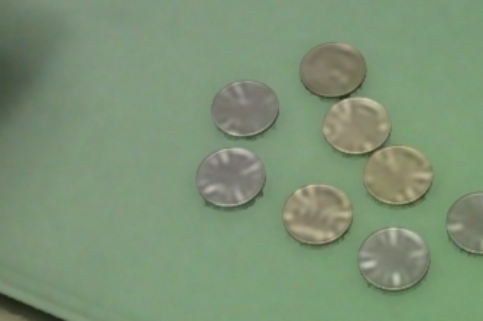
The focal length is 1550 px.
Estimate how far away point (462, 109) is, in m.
0.542
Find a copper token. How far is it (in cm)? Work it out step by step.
Position in the image: (320, 226)
Edges: (281, 214), (352, 214)
Apparent size = 352 − 281 = 71 px
Physical size ≈ 2.4 cm
Depth = focal length × physical size ÷ apparent size = 1550 × 2.4 ÷ 71 = 52.4 cm
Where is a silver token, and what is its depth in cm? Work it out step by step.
Position in the image: (252, 109)
Edges: (211, 109), (278, 109)
Apparent size = 278 − 211 = 67 px
Physical size ≈ 2.4 cm
Depth = focal length × physical size ÷ apparent size = 1550 × 2.4 ÷ 67 = 55.5 cm
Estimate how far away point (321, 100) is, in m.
0.547
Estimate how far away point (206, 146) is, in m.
0.539
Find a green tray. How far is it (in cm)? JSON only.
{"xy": [122, 7], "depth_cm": 57.3}
